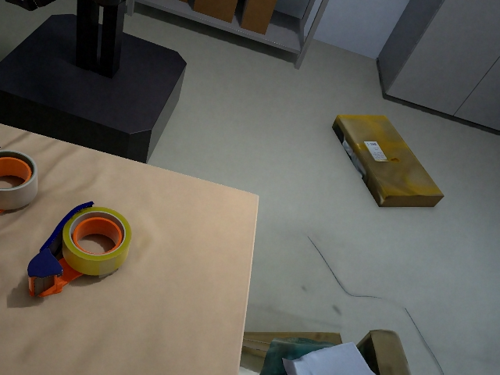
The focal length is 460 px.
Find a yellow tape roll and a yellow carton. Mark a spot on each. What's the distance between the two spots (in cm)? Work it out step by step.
Yellow tape roll: pixel (76, 258), depth ≈ 65.3 cm
Yellow carton: pixel (360, 139), depth ≈ 227.9 cm
Gap in the image plane ≈ 86.4 cm
Depth gap = 227.9 - 65.3 = 162.6 cm
Straight-line distance = √(gap in the image plane² + depth gap²) = √(86.4² + 162.6²) = 184.1 cm
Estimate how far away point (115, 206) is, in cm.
78.2
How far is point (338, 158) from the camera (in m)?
2.276
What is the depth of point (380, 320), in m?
1.709
